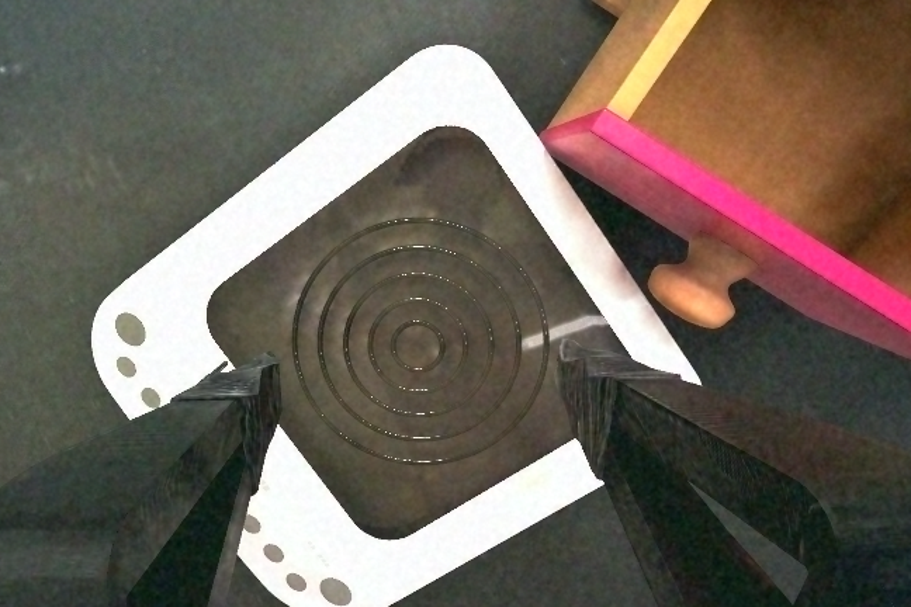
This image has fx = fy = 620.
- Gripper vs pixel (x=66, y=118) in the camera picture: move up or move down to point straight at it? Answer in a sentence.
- In my own camera frame, to point at pixel (x=66, y=118) I have to go up.
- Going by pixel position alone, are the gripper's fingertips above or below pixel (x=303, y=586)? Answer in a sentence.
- The gripper's fingertips appear above pixel (x=303, y=586) in the frame.
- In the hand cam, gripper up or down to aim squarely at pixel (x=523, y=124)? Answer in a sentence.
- In my own camera frame, to point at pixel (x=523, y=124) I have to go up.
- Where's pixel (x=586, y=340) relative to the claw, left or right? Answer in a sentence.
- With respect to the fingers, pixel (x=586, y=340) is located on the right.
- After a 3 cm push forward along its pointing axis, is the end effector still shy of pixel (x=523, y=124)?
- Yes.
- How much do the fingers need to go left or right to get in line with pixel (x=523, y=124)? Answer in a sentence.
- The arm's lateral step to align the jaws with pixel (x=523, y=124) is 3.7 cm to the right.
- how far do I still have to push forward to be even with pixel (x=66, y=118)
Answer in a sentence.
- To be level with pixel (x=66, y=118), the gripper must still advance 12.7 cm.
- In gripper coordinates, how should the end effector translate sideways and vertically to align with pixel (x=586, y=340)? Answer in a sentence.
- The sideways and vertical offset from the gripper's axis to pixel (x=586, y=340) is 6.1 cm to the right and 2.8 cm down.
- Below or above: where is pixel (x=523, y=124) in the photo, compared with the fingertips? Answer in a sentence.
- In the photo, pixel (x=523, y=124) is above the fingertips.
